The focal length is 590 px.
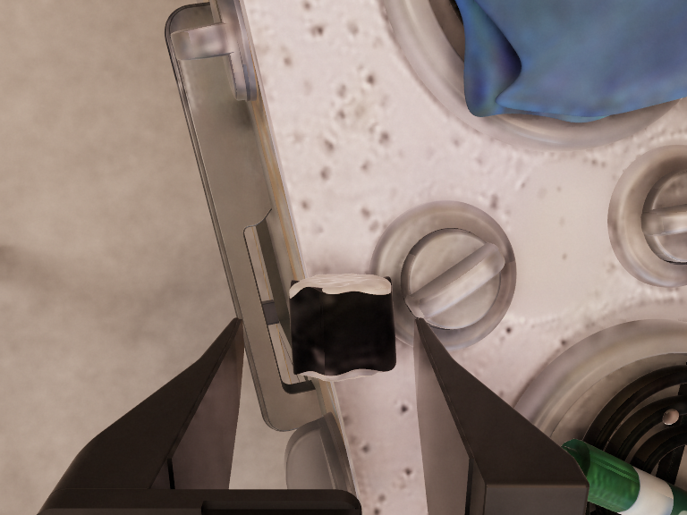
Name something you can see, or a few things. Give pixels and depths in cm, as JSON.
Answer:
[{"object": "stove knob", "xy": [436, 265], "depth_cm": 20.1}]

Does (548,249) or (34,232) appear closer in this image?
(548,249)

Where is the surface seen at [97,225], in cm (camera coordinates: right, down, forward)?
(-31.4, -4.1, 75.8)

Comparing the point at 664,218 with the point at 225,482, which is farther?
the point at 664,218

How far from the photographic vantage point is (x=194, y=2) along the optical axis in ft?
2.471

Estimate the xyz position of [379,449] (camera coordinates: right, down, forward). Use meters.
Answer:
(0.013, 0.070, 0.216)

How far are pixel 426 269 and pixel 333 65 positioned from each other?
0.246ft

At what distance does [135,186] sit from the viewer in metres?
0.762

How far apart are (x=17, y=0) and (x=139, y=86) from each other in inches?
6.55

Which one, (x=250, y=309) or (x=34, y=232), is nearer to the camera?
(x=250, y=309)

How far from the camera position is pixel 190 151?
77.1 cm

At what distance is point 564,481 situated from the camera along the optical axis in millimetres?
115

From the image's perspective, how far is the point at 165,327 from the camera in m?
0.788

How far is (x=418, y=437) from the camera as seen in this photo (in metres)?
0.218

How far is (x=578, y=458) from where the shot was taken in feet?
0.643

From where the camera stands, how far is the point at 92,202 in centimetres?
75.4

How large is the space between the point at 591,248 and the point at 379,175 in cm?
8.7

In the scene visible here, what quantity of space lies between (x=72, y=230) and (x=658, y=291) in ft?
2.298
